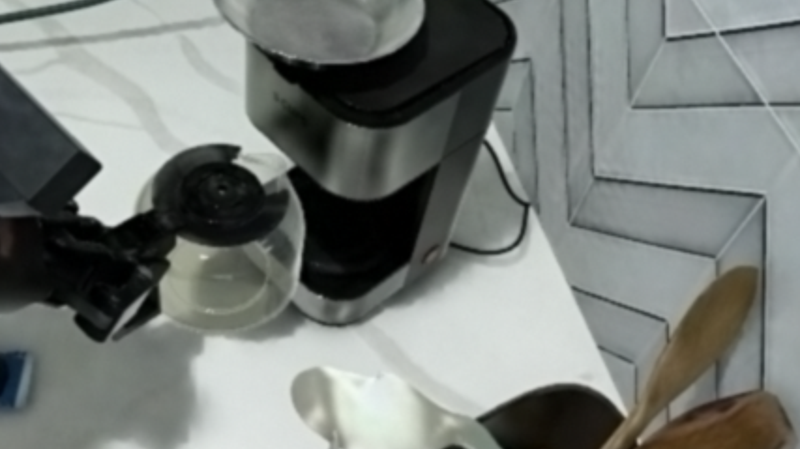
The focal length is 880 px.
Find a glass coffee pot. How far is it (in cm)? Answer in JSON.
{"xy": [242, 197], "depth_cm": 61.9}
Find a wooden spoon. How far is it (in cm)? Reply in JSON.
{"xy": [681, 352], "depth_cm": 55.8}
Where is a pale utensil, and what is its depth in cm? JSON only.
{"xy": [420, 425], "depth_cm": 54.9}
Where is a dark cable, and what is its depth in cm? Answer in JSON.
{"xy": [72, 6], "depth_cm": 83.9}
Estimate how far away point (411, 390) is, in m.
0.544
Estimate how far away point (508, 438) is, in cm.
67.7
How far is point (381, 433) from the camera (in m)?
0.543
